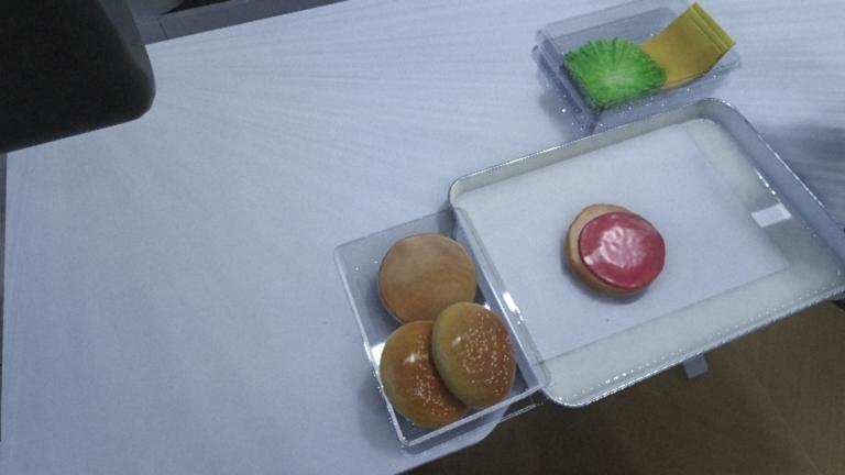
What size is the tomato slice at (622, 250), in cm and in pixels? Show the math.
True size ≈ 8.3 cm
Edges: (591, 219), (653, 281)
Size in pixels = √((653 − 591)² + (281 − 219)²) = 88 px
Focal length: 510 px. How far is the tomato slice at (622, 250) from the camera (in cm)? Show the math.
Depth = focal length × true size ÷ size in pixels = 510 × 8.3 ÷ 88 = 48.1 cm
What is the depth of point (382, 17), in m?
0.704
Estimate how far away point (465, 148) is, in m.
0.598
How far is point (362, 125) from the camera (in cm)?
61.1
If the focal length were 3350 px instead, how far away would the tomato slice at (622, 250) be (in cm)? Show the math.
Depth = focal length × true size ÷ size in pixels = 3350 × 8.3 ÷ 88 = 316.0 cm
